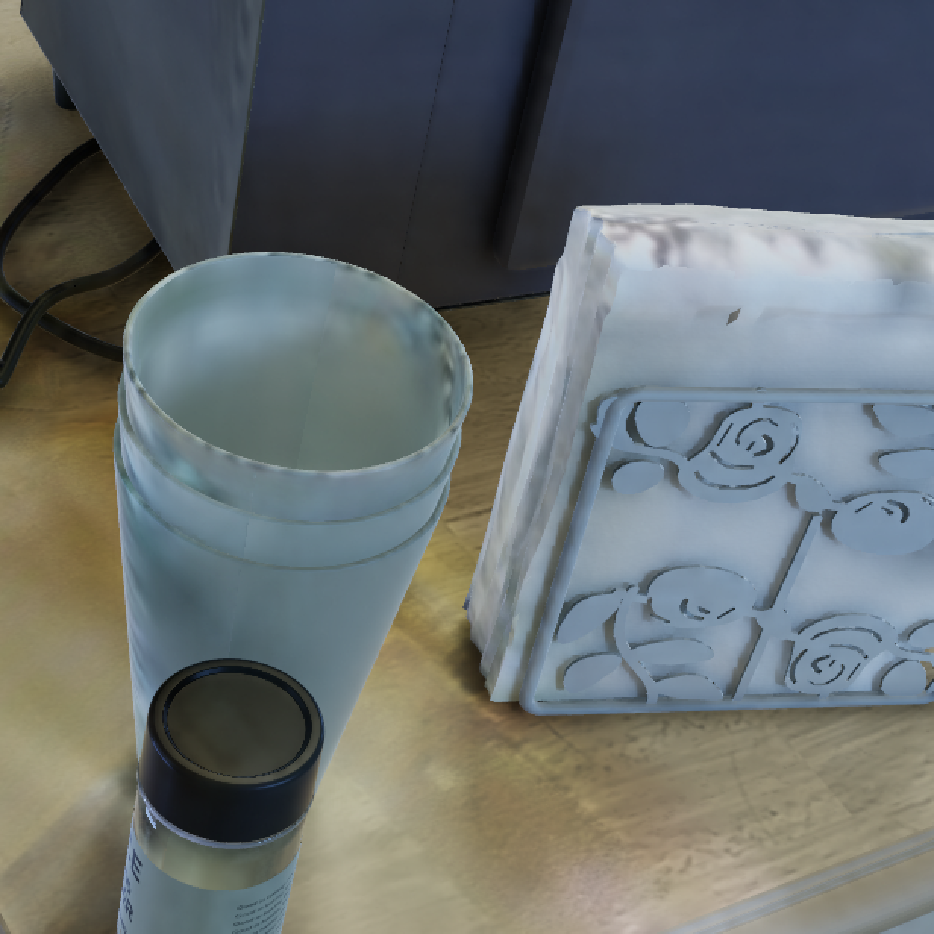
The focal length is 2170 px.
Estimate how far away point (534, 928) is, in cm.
63.3
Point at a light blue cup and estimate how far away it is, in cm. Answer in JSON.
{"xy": [388, 525], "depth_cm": 54.2}
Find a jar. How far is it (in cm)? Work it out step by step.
Location: (234, 863)
Endpoints: (130, 830), (296, 860)
Size in the image = sqrt((296 - 130)**2 + (860 - 830)**2) = 169 px
Physical size ~ 4.3 cm
Distance from the camera = focal length * physical size / size in the image = 2170 * 4.3 / 169 = 55.2 cm
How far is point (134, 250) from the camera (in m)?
0.843
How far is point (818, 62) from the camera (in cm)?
78.2
